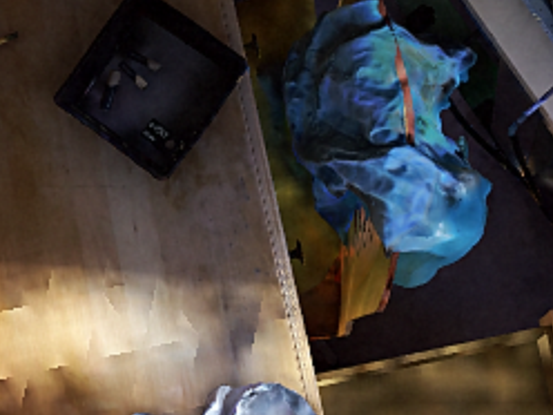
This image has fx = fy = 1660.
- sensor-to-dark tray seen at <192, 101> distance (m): 1.98
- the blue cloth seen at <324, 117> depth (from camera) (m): 1.99
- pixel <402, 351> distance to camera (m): 2.69
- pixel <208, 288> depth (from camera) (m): 1.95
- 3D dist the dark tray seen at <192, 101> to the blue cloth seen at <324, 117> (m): 0.16
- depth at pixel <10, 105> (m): 2.00
